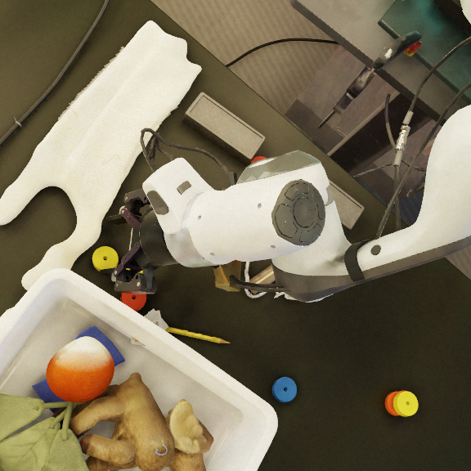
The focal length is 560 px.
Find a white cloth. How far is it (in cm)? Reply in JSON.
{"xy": [71, 158], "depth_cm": 81.4}
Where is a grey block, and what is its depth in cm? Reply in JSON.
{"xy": [246, 141], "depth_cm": 89.3}
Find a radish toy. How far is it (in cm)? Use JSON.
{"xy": [91, 370], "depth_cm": 68.6}
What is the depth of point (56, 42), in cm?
87.3
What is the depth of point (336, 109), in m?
0.96
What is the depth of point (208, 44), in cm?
177.4
